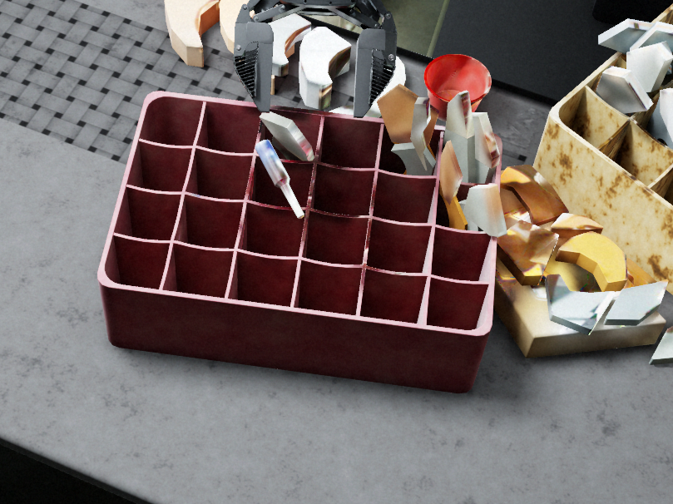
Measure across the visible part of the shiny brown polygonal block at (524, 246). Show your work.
Actual size ≈ 6.6 cm
Edge pixels: (512, 275), (534, 224)
Size in pixels = √((534 − 512)² + (275 − 224)²) = 56 px
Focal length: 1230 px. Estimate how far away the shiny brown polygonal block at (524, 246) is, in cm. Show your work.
Depth = focal length × actual size ÷ size in pixels = 1230 × 6.6 ÷ 56 = 145.0 cm
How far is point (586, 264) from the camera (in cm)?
138.0
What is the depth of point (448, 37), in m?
1.774
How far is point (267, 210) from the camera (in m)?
1.344
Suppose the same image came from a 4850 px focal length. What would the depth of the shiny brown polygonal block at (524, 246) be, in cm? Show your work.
Depth = focal length × actual size ÷ size in pixels = 4850 × 6.6 ÷ 56 = 571.6 cm
